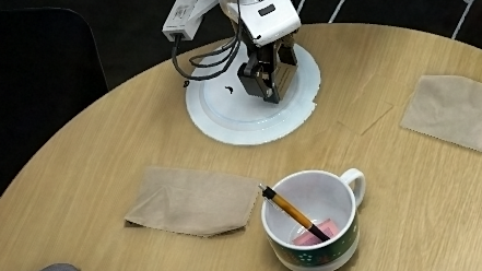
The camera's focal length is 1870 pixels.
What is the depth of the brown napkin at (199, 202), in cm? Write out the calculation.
Real size ≈ 15.8 cm
Edges: (137, 193), (251, 210)
Apparent size = √((251 - 137)² + (210 - 193)²) = 115 px
Depth = focal length · real size / apparent size = 1870 · 15.8 / 115 = 256.9 cm
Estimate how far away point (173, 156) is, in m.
2.51
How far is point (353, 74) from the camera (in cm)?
256.0
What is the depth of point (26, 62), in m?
2.94
